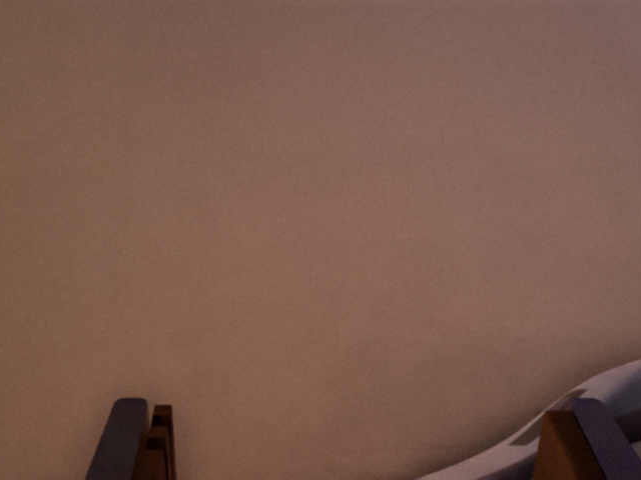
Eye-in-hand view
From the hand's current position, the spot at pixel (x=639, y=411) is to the right.
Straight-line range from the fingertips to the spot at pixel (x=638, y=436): 5 cm.
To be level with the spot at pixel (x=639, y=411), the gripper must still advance 2 cm.
